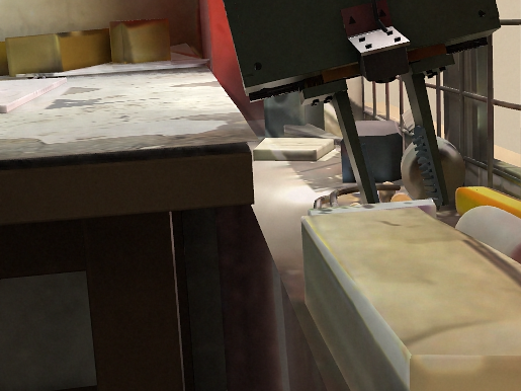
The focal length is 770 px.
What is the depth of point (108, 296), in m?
0.537
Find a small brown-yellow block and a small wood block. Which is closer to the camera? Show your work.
Small brown-yellow block: pixel (149, 43), depth: about 109.3 cm
Small wood block: pixel (311, 150), depth: about 70.9 cm
Compare the depths: 70.9 < 109.3
Closer: small wood block
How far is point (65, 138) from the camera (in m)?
0.463
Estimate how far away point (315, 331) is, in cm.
32.6
